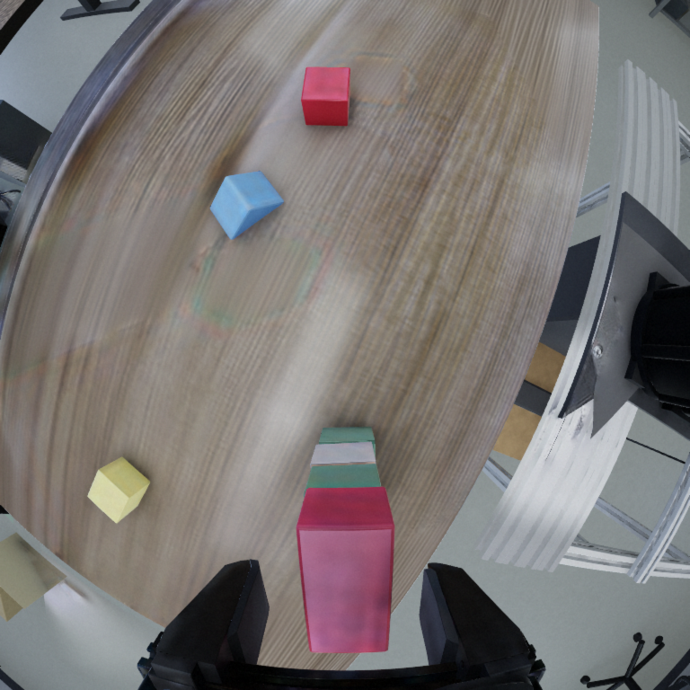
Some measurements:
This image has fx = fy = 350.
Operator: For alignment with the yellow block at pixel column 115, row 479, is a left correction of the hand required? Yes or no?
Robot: yes
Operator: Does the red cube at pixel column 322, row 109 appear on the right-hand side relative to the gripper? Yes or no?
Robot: no
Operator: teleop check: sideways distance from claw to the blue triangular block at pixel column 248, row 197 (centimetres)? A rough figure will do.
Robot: left: 6 centimetres
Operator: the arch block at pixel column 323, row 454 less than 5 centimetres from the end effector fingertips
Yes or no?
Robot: no
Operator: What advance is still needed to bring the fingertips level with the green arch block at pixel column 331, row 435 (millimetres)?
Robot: approximately 97 millimetres
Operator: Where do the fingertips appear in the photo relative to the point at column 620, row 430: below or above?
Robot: below
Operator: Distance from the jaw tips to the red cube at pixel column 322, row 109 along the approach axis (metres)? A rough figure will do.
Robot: approximately 0.09 metres
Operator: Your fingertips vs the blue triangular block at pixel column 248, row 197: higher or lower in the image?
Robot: lower
